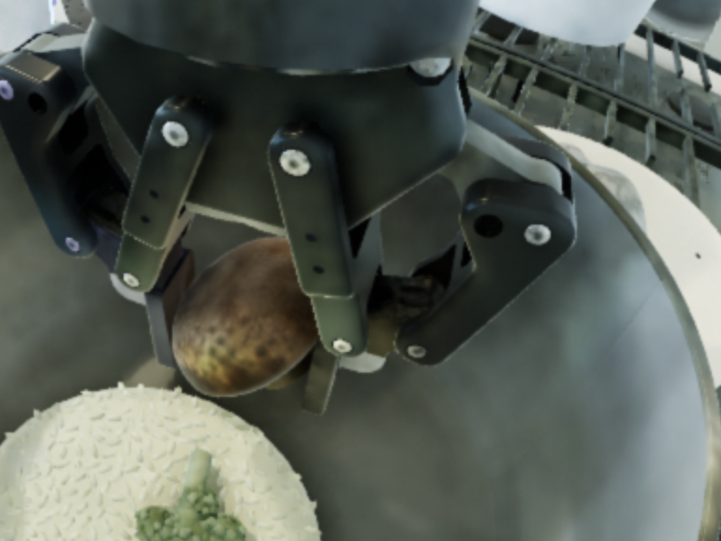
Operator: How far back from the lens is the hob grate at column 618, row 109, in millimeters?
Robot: 444
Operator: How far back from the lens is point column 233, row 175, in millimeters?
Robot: 126
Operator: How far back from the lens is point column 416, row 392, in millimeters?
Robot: 217
